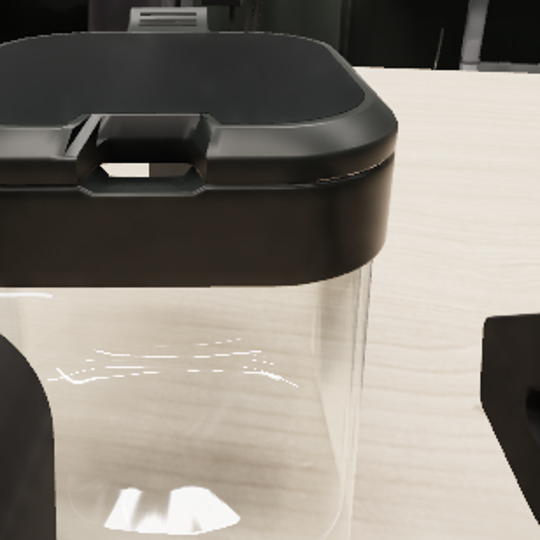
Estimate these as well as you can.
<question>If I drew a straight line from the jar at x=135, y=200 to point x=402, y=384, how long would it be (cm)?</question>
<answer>11.7</answer>
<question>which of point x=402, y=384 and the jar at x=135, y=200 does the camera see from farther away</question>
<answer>point x=402, y=384</answer>
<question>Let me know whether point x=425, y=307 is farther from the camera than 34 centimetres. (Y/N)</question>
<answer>N</answer>
